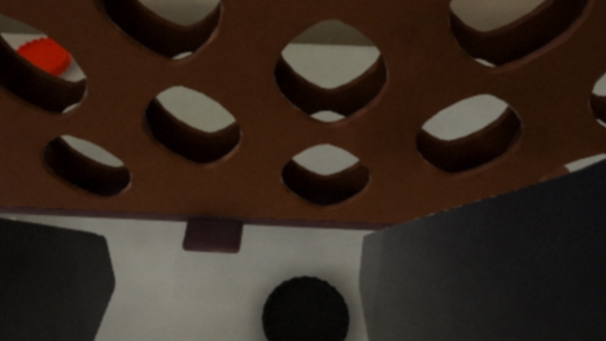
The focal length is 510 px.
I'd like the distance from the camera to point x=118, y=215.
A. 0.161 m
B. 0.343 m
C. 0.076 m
A. 0.161 m
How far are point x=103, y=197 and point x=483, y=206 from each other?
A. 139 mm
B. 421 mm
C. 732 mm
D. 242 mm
A. 139 mm
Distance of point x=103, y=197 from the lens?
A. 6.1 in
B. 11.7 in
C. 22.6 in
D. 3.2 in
A. 6.1 in
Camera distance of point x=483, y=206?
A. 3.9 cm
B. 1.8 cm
A. 3.9 cm
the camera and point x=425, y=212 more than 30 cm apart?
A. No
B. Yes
A. No
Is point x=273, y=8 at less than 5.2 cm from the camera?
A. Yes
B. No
B. No
